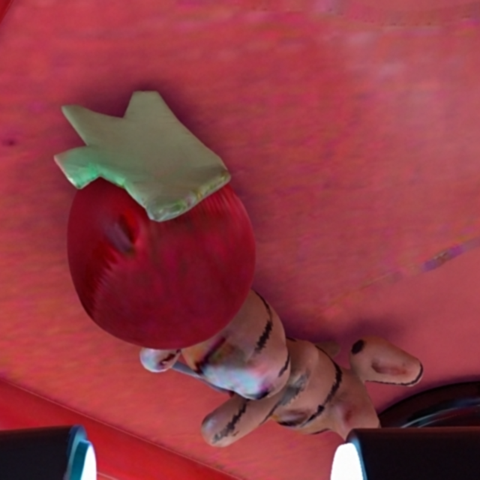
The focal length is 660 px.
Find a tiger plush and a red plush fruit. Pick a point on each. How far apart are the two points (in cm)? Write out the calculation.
Tiger plush: pixel (253, 384), depth: about 17.6 cm
Red plush fruit: pixel (131, 198), depth: about 13.4 cm
Offset in the image plane: about 5.4 cm
Depth offset = 17.6 - 13.4 = 4.2 cm
Straight-line distance = sqrt(offset in the image plane^2 + depth offset^2) = sqrt(5.4^2 + 4.2^2) = 6.8 cm
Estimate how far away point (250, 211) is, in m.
0.182
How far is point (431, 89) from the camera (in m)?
0.162
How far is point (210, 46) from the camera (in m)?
0.153
